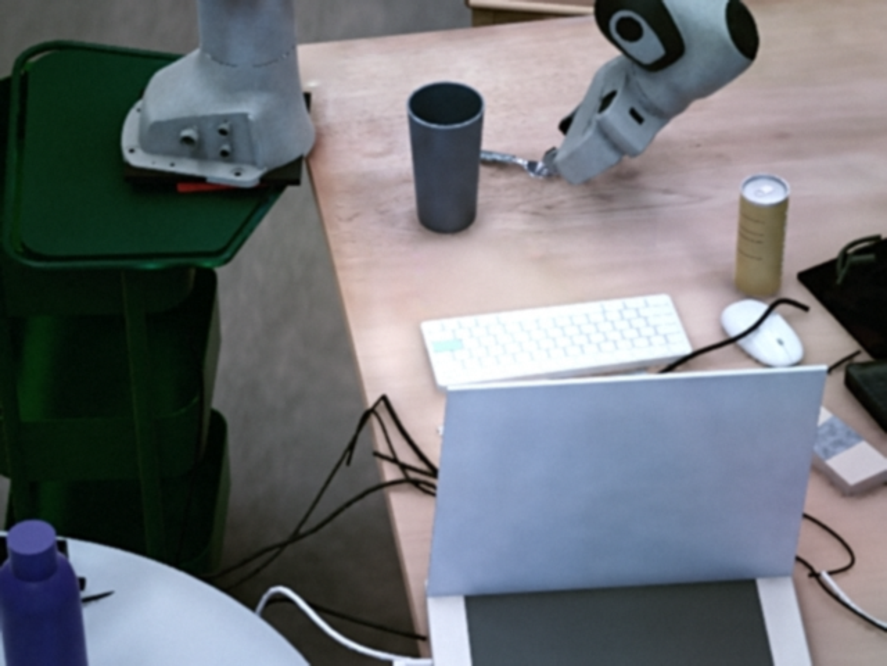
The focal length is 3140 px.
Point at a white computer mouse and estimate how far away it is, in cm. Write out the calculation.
Pixel: (769, 337)
Edges: (758, 328), (788, 364)
Size in the image = sqrt((788 - 758)^2 + (364 - 328)^2) = 47 px
Physical size: about 5.3 cm
Depth = focal length * physical size / size in the image = 3140 * 5.3 / 47 = 354.1 cm
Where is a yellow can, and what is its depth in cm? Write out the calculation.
Pixel: (753, 272)
Edges: (757, 296), (765, 175)
Size in the image = sqrt((765 - 757)^2 + (296 - 175)^2) = 121 px
Physical size: about 13.7 cm
Depth = focal length * physical size / size in the image = 3140 * 13.7 / 121 = 355.5 cm
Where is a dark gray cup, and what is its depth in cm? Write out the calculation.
Pixel: (437, 128)
Edges: (445, 80), (445, 234)
Size in the image = 234 - 80 = 154 px
Physical size: about 17.4 cm
Depth = focal length * physical size / size in the image = 3140 * 17.4 / 154 = 354.8 cm
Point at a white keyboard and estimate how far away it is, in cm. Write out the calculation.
Pixel: (458, 347)
Edges: (429, 357), (681, 327)
Size in the image = sqrt((681 - 429)^2 + (357 - 327)^2) = 254 px
Physical size: about 27.6 cm
Depth = focal length * physical size / size in the image = 3140 * 27.6 / 254 = 341.2 cm
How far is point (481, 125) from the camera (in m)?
3.457
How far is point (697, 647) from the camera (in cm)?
301.7
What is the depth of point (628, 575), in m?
3.075
